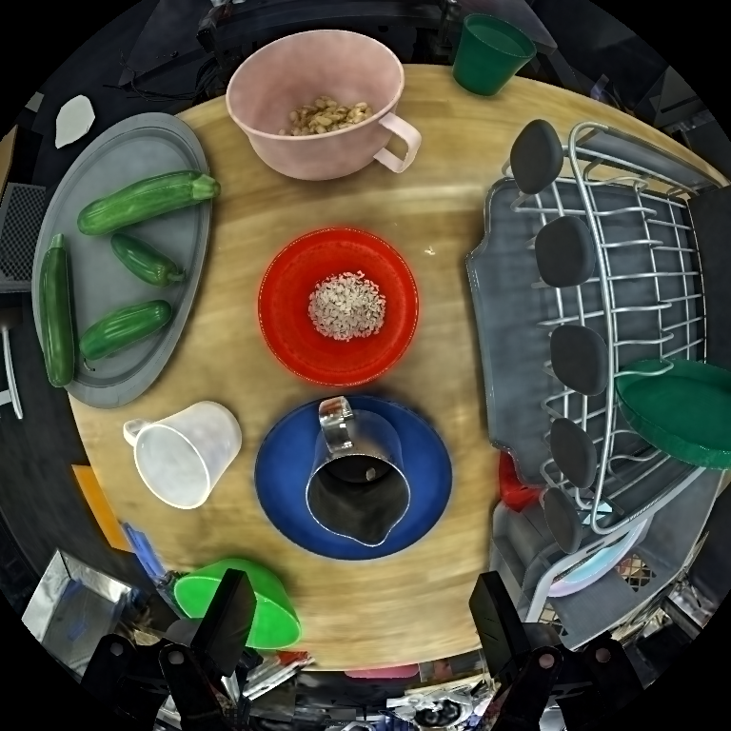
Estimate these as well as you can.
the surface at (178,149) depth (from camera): 21 centimeters
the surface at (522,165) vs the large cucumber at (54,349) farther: The large cucumber at (54,349)
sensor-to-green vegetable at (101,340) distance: 20 centimeters
